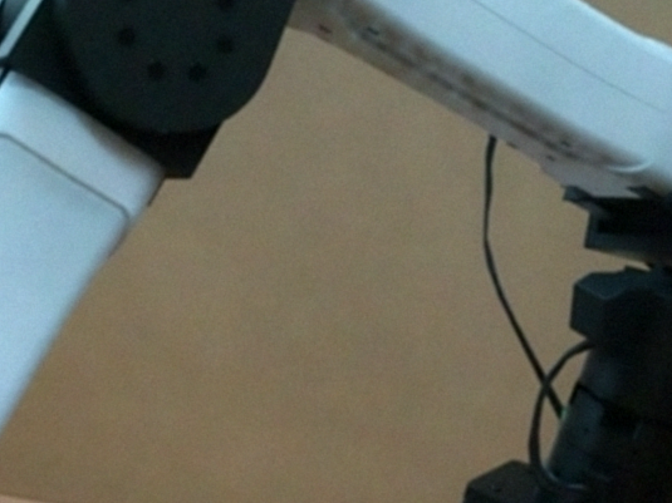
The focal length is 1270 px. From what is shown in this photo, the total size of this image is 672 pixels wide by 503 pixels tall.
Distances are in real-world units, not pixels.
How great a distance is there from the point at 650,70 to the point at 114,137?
0.211 meters

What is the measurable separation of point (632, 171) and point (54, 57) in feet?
0.727

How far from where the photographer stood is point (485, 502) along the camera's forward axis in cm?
52.5

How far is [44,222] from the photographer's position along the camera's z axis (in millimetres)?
363

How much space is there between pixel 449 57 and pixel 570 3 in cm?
5.7

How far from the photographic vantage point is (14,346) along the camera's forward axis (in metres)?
0.365

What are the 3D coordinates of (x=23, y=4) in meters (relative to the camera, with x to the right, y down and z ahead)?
(-0.092, -0.073, 0.383)

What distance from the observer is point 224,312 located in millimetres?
1165

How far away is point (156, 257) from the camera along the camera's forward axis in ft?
3.947

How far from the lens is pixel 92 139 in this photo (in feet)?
1.195

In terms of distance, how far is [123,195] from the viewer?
14.58 inches

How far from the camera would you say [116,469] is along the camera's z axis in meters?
1.226

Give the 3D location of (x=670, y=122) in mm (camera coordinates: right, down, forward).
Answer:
(125, -48, 472)

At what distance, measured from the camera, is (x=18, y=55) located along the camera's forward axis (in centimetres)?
35.1

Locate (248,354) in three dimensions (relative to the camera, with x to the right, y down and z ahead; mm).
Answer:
(-79, 93, 1152)

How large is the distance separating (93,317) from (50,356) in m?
0.067

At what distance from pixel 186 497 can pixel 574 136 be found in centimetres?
80.4
